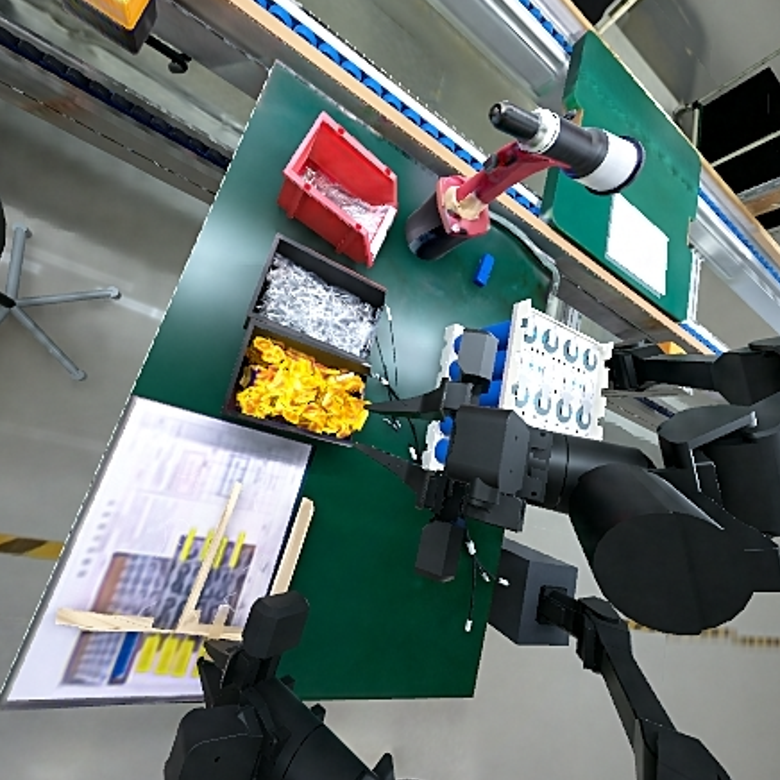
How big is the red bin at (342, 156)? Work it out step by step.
Real size ≈ 15.7 cm
Opposite edges: (293, 155), (390, 225)
Apparent size = sqrt((390 - 293)^2 + (225 - 155)^2) = 120 px
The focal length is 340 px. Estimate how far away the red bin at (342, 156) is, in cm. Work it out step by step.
Distance = focal length * real size / apparent size = 340 * 15.7 / 120 = 44.5 cm
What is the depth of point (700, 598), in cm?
14.7
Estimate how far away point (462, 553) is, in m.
0.55
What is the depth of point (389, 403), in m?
0.29
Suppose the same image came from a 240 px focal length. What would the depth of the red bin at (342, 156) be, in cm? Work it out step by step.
Distance = focal length * real size / apparent size = 240 * 15.7 / 120 = 31.4 cm
